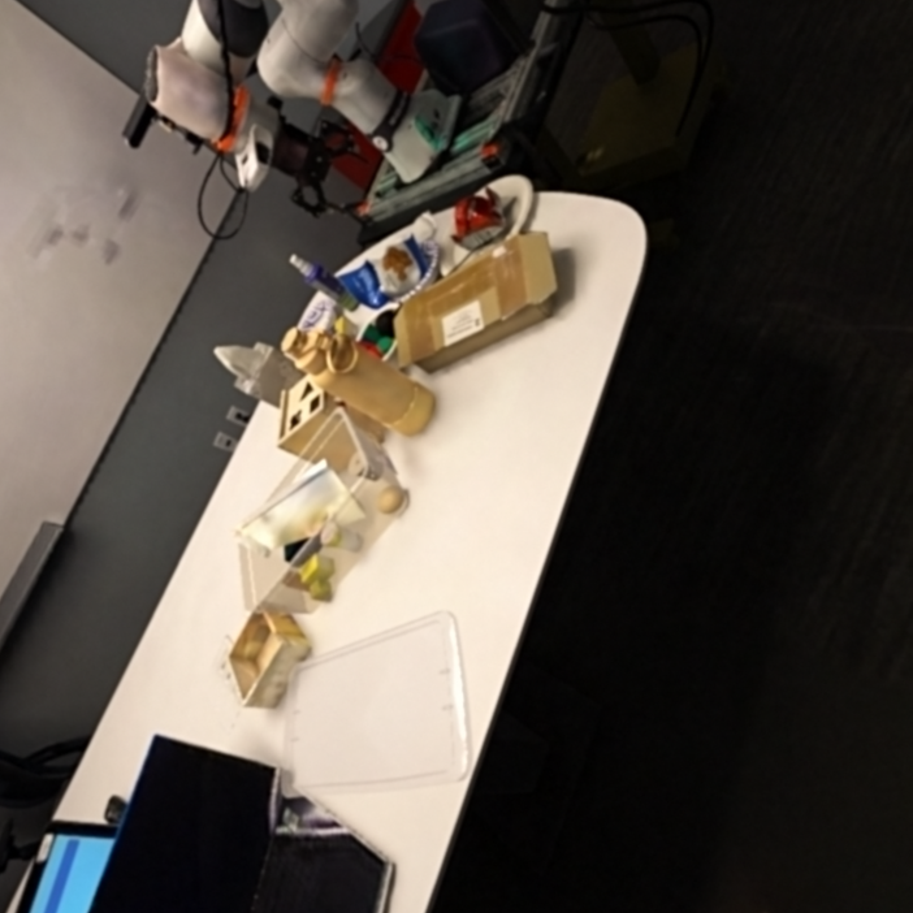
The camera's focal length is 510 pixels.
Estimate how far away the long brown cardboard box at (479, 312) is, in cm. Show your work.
True span ≈ 13.6 cm
Edges: (458, 268), (494, 343)
Span in pixels = sqrt((494 - 458)^2 + (343 - 268)^2) = 83 px
Depth = focal length * true span / span in pixels = 510 * 13.6 / 83 = 83.6 cm
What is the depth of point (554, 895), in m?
1.143
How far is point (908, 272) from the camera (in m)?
1.135
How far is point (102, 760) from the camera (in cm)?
127.6
